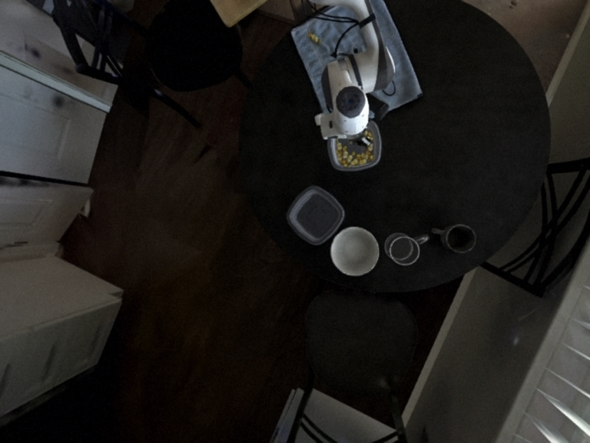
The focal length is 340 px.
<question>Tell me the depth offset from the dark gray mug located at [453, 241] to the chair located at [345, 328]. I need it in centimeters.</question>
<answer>By about 34.5cm.</answer>
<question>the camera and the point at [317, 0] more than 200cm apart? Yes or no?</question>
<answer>No</answer>
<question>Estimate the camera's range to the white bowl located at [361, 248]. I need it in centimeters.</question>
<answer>119.5cm or so.</answer>
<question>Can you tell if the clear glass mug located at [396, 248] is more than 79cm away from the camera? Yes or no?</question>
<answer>Yes</answer>
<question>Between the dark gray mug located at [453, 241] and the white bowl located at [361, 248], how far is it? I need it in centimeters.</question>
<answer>Close to 30.6cm.</answer>
